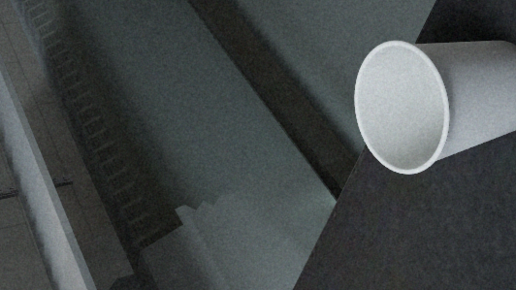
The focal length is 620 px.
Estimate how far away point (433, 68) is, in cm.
35.1
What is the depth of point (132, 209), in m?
1.417
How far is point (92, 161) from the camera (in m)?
1.558
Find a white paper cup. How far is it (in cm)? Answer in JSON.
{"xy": [417, 102], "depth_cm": 43.7}
